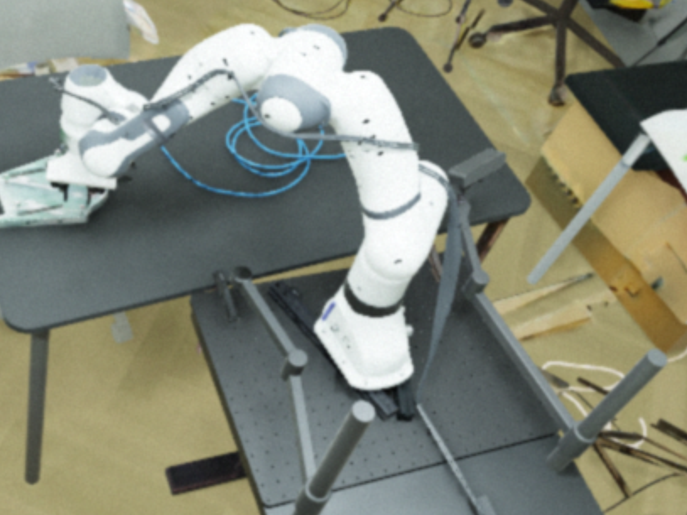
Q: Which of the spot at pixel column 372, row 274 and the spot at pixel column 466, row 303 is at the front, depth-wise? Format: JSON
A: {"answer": "spot at pixel column 372, row 274"}
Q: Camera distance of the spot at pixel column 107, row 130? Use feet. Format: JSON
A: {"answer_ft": 6}
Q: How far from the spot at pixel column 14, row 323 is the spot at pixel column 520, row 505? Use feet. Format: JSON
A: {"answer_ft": 3}
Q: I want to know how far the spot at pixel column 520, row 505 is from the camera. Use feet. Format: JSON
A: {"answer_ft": 6}
